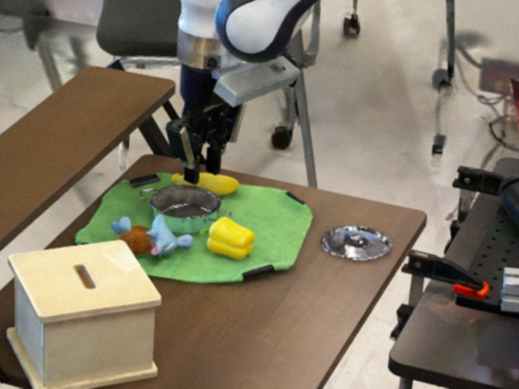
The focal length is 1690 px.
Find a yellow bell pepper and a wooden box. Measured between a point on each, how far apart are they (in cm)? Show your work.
Yellow bell pepper: at (226, 237), depth ~ 226.5 cm
Wooden box: at (86, 298), depth ~ 196.2 cm
Difference in the image plane ~ 17.0 cm
Depth difference = 226.5 - 196.2 = 30.3 cm
Distance = sqrt(difference in the image plane**2 + depth difference**2) = sqrt(17.0**2 + 30.3**2) = 34.7 cm
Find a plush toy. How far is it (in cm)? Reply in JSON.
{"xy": [162, 238], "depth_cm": 225.8}
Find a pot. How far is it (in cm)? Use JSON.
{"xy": [190, 204], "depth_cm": 240.9}
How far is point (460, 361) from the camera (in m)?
1.94
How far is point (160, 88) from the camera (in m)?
2.48
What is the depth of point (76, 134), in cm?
232.4
